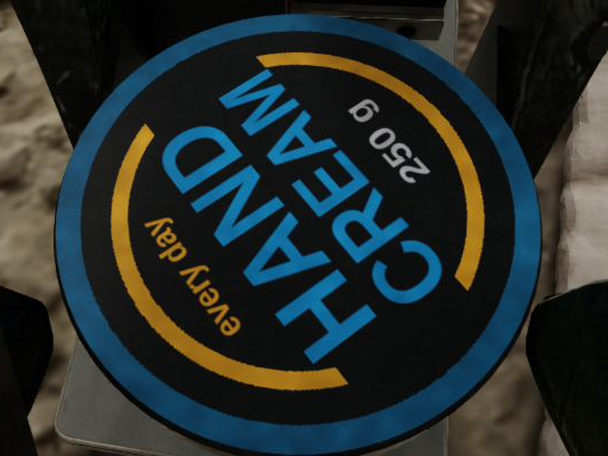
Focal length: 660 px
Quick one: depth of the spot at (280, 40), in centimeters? I'd estimate 13.4 cm.
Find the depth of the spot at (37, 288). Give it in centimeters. I'd say 21.9 cm.
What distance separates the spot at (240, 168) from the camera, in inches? 4.8 in.
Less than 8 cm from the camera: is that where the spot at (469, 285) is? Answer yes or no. No
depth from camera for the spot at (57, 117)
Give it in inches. 9.6 in from the camera.
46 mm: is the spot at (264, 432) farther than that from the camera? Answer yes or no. Yes
